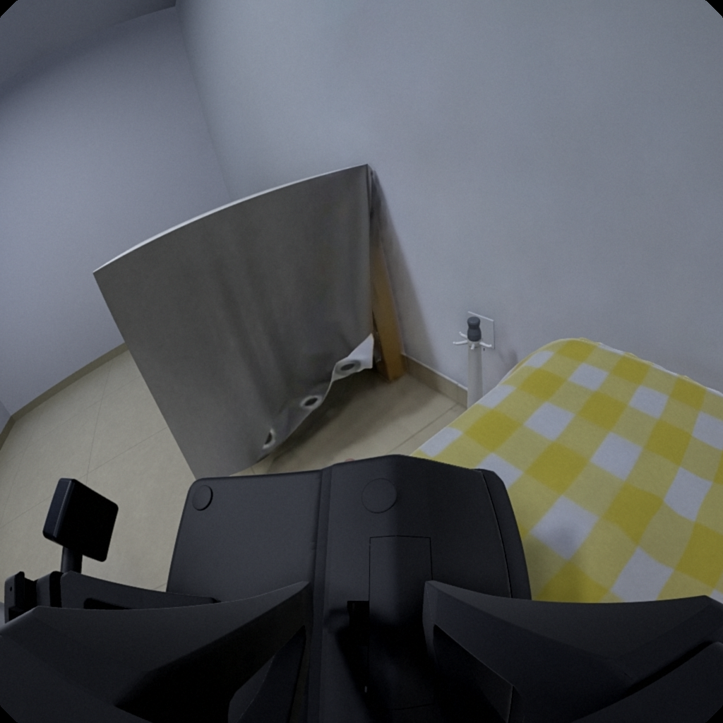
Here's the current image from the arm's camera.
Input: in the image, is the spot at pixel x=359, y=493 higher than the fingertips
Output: yes
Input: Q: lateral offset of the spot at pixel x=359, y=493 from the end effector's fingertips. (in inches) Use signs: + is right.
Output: -0.1
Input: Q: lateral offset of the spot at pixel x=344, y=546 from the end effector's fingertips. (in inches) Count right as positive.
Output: -0.3
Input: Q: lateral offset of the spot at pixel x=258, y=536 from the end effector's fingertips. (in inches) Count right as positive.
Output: -1.6
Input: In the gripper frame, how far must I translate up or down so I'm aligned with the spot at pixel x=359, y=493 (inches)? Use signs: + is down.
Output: -1.1
